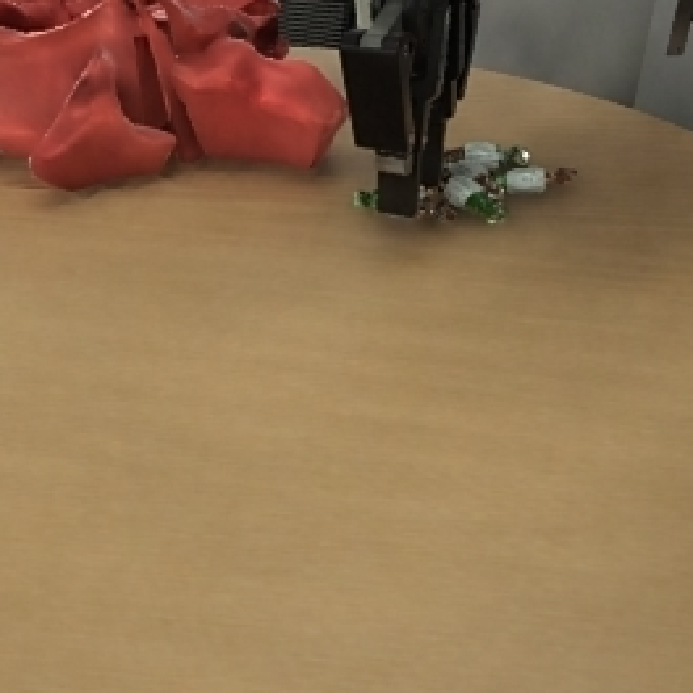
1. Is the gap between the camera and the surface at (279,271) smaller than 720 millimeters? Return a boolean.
true
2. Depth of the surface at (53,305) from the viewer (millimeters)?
approx. 319 millimeters
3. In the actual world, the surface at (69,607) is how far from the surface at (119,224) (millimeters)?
approx. 238 millimeters
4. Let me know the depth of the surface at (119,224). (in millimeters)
approx. 385 millimeters
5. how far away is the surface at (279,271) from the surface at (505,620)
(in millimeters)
approx. 198 millimeters
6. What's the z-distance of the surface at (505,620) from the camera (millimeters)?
approx. 195 millimeters
